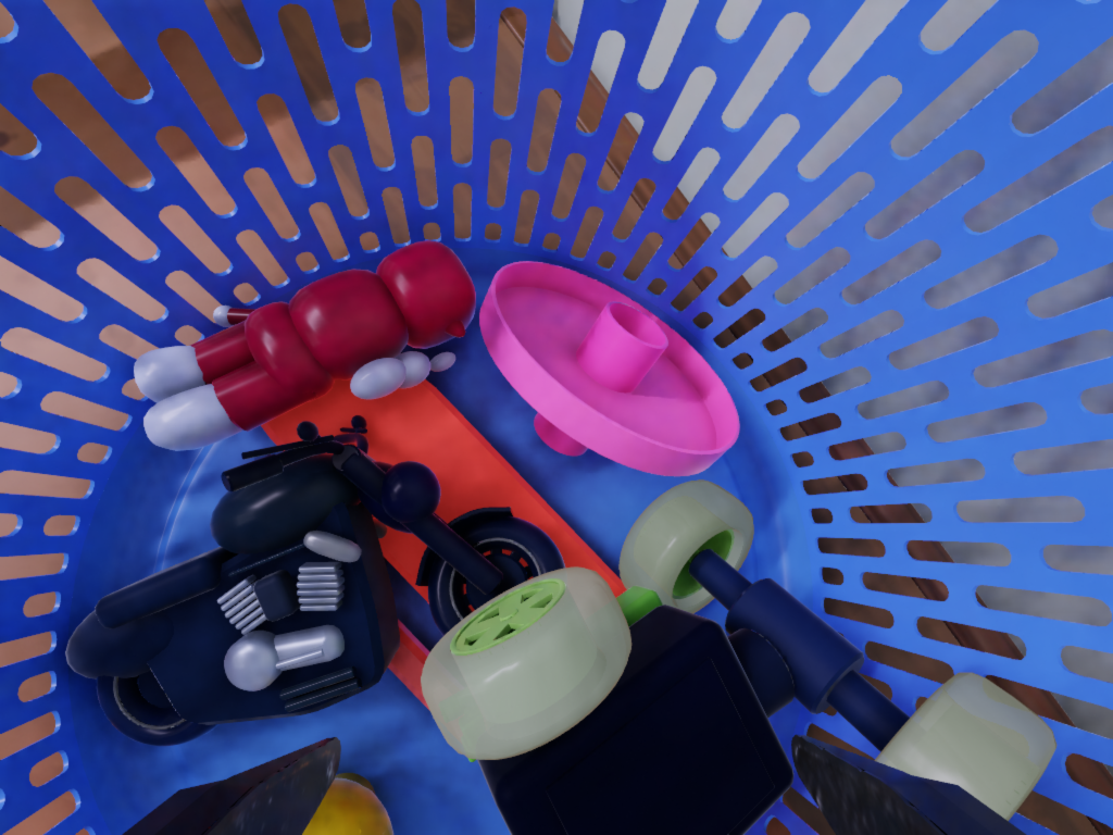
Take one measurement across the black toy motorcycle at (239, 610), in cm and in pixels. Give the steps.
True span: about 16.8 cm
Endpoints: (98, 698), (440, 487)
Span in pixels = sqrt((440 - 98)^2 + (698 - 487)^2) = 402 px
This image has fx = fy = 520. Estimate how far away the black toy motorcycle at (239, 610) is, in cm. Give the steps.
Distance from the camera = focal length * true span / span in pixels = 520 * 16.8 / 402 = 21.7 cm
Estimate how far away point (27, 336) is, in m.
0.267
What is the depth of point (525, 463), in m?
0.296
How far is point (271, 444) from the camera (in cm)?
27.4
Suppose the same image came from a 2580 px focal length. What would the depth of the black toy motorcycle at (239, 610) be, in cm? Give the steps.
Distance from the camera = focal length * true span / span in pixels = 2580 * 16.8 / 402 = 107.8 cm
